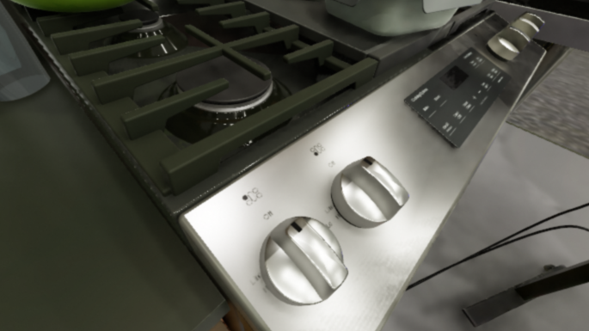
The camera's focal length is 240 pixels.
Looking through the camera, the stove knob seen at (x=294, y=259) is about 131 millimetres away.
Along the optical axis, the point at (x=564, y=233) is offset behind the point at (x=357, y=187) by 1140 millimetres.
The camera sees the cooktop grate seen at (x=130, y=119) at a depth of 168 millimetres.
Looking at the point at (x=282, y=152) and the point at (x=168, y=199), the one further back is the point at (x=282, y=152).
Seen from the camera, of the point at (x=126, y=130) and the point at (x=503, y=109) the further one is the point at (x=503, y=109).
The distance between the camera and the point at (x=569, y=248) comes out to 1258 millimetres.
